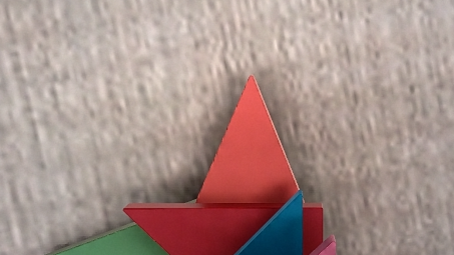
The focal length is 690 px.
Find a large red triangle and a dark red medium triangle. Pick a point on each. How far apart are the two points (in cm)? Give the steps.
Large red triangle: at (260, 163), depth ≈ 17.8 cm
Dark red medium triangle: at (200, 245), depth ≈ 17.4 cm
Gap across the image ≈ 2.5 cm
Depth gap = 17.8 - 17.4 = 0.4 cm
Distance = sqrt(gap across the image^2 + depth gap^2) = sqrt(2.5^2 + 0.4^2) = 2.5 cm
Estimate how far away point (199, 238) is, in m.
0.174
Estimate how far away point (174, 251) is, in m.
0.175
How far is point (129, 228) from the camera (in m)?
0.185
